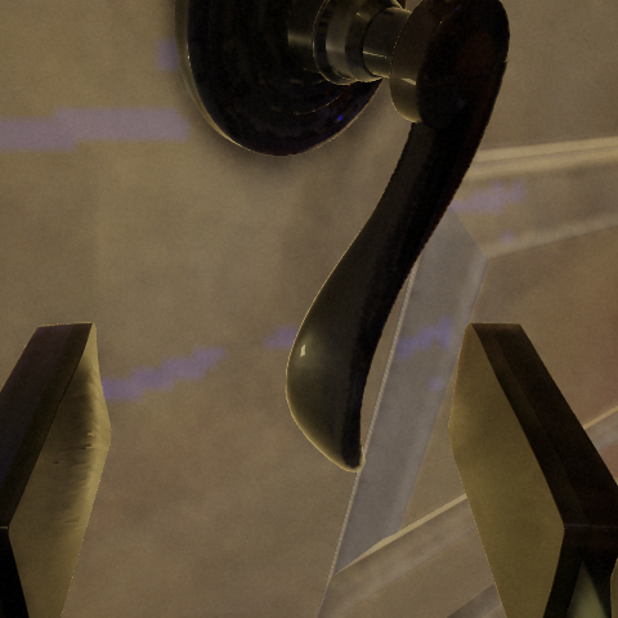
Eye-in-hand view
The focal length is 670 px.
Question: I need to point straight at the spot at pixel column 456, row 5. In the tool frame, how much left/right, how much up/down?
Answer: 3.2 cm to the right, then 4.7 cm up

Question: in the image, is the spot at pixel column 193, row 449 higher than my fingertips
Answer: no

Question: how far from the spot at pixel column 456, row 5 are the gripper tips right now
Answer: 7.3 cm

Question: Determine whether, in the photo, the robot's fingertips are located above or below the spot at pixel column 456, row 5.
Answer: below

